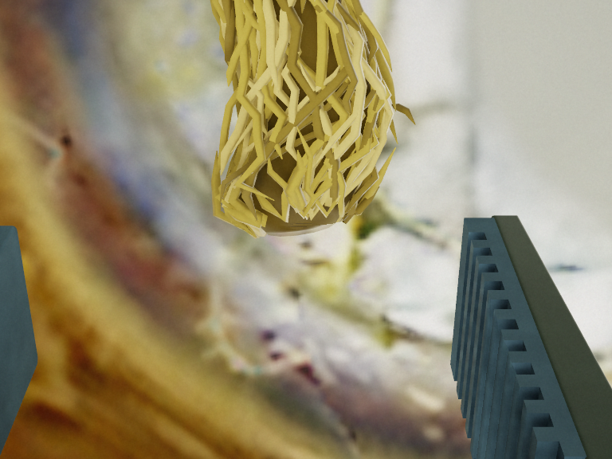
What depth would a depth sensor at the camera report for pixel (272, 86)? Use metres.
0.231 m.
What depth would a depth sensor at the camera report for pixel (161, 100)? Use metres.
0.247 m.
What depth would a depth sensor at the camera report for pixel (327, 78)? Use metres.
0.229 m.
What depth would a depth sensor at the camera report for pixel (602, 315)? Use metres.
0.281 m.
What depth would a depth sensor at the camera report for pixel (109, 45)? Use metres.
0.238 m.
